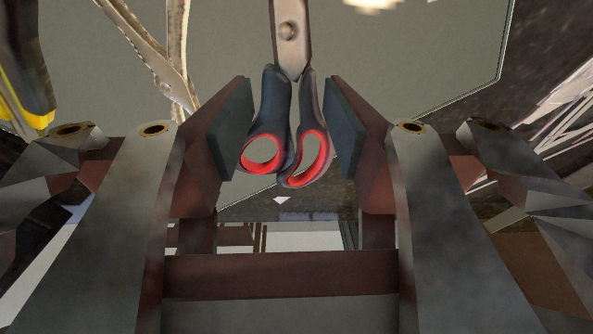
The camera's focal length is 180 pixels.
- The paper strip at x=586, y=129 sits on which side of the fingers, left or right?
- right
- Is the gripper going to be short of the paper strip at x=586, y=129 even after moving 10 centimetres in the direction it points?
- no
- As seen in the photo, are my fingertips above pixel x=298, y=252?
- yes
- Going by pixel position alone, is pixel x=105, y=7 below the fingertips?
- no
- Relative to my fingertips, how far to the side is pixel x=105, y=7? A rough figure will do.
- 10 centimetres left
